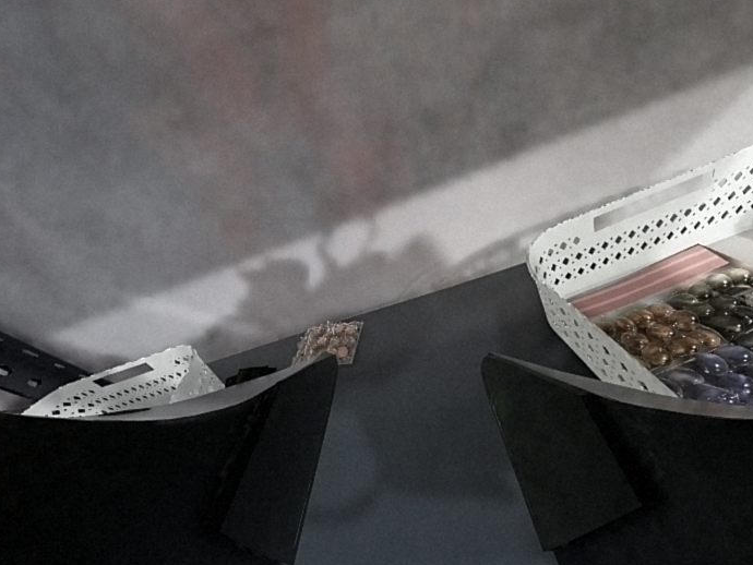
Query: Side of the spot at <176, 397> with respect to the end effector: left or right?
Result: Left.
Query: What's the distance to the spot at <176, 397> from the camera position in cm? A rough figure will do.
Result: About 23 centimeters.
Query: What's the sideways correction so the jaws line up with the spot at <367, 300> in cm? A rough figure will do.
Result: 4 centimeters to the left.
Query: Is the pointing axis of your fingers within 4.7 centimeters of the spot at <491, 95>?
Result: Nope.
Query: What's the range from the camera to the spot at <491, 95> in cm? A rough figure will do.
Result: About 20 centimeters.
Query: What forward advance puts the fingertips level with the spot at <367, 300> in cm? A rough figure will do.
Result: About 18 centimeters.
